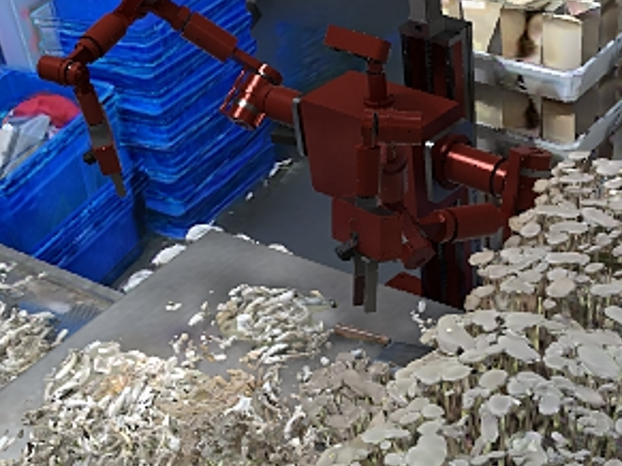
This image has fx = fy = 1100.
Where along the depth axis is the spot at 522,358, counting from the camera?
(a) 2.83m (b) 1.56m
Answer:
(b)
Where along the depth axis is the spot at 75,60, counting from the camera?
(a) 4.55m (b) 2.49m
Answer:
(b)
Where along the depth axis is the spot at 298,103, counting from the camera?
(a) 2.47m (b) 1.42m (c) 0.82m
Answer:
(a)
